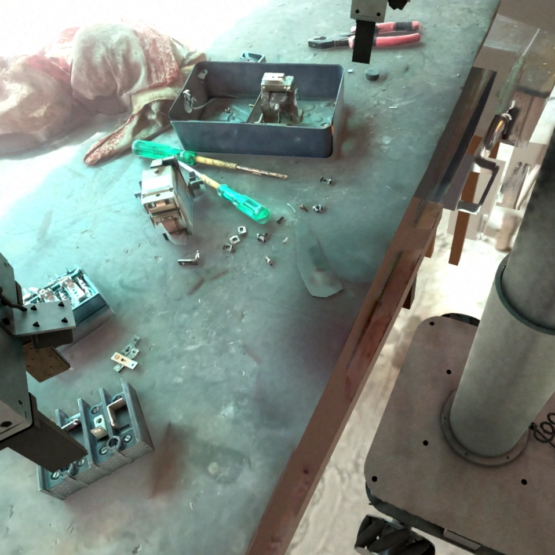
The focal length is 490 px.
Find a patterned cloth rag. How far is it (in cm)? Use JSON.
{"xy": [122, 51], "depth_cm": 73.4}
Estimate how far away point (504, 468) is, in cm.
107.5
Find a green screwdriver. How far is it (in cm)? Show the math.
Pixel: (157, 153)
Opposite edges: (131, 146), (287, 177)
Apparent size = √((287 - 131)² + (177 - 146)²) = 159 px
Actual size ≈ 22.7 cm
Distance = focal length · actual size / apparent size = 490 · 22.7 / 159 = 70.0 cm
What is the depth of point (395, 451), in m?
1.11
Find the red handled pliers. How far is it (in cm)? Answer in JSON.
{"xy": [330, 40], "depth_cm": 83.1}
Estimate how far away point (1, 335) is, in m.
0.29
